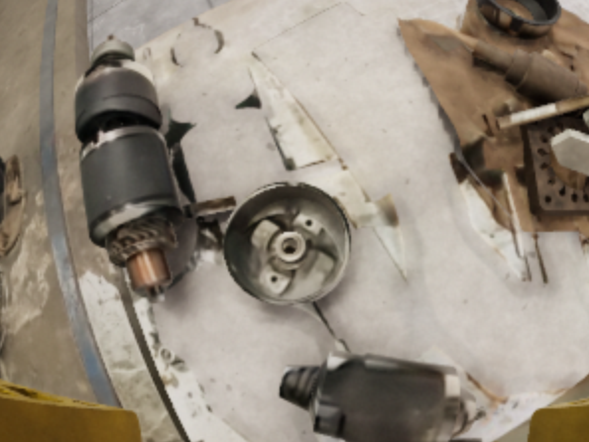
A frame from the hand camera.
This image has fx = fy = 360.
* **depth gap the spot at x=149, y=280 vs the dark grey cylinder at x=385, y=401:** 37 millimeters
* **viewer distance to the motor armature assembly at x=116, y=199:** 175 millimeters
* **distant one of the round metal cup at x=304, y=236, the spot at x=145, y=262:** the round metal cup at x=304, y=236
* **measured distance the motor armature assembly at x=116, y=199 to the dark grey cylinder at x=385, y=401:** 168 millimeters
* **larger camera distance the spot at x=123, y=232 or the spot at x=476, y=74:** the spot at x=476, y=74
